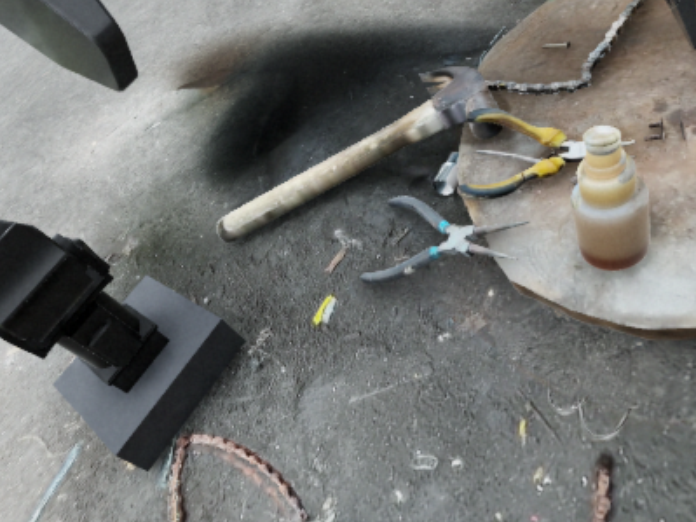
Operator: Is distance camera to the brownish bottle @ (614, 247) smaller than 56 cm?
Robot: yes
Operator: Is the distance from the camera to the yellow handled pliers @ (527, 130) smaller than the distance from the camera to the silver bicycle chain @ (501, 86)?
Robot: yes
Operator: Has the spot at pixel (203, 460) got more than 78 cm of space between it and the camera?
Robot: no
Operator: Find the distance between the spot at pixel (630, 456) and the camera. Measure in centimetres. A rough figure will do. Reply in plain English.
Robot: The camera is 35 cm from the spot at pixel (630, 456).
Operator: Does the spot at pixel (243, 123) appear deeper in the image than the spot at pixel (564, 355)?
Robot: yes
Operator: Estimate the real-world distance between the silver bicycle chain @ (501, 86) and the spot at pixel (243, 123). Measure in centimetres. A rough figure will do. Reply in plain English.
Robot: Roughly 35 cm in a straight line.
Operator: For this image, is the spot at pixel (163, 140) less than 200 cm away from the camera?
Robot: yes
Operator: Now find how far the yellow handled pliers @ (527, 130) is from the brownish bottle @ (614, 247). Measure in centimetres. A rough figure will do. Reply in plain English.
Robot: Estimated: 13 cm.
